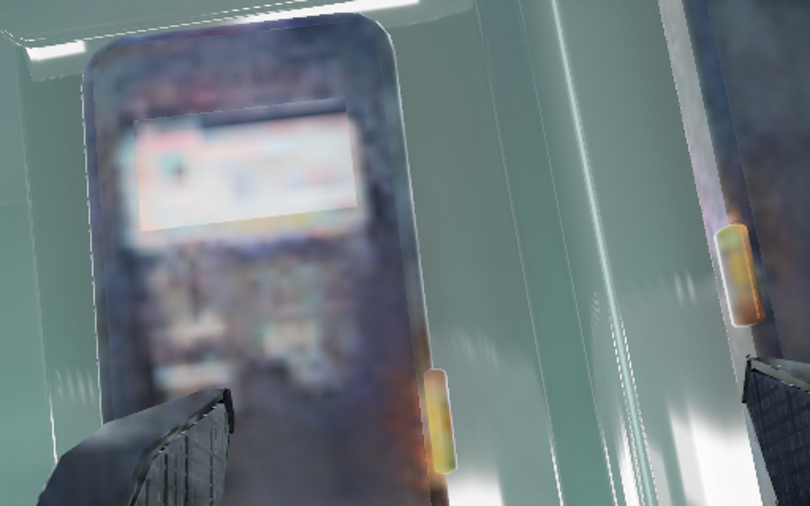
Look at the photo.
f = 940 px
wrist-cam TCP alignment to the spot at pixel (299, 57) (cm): 2.5 to the left / 2.4 up
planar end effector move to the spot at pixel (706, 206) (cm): 3.5 to the right / 0.2 up
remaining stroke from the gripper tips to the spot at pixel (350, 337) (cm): 2.0
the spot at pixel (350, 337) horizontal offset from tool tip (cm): 1.8 to the left
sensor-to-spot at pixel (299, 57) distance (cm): 13.4
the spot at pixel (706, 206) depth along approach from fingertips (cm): 3.9
